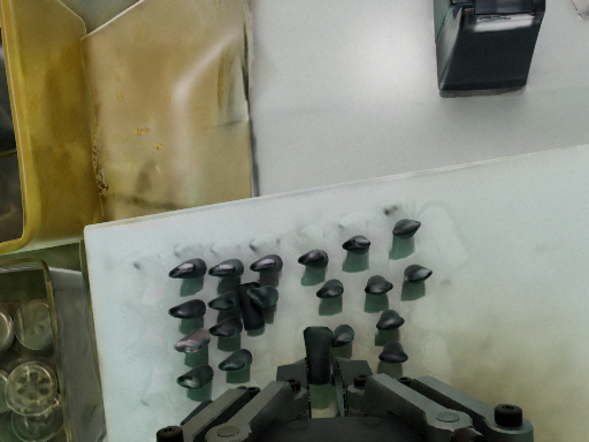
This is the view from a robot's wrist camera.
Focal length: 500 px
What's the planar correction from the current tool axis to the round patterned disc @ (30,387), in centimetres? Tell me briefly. Move the gripper 20.1 cm to the left and 5.9 cm down.
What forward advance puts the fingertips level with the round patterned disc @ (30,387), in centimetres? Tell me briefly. About 13.1 cm, forward only.
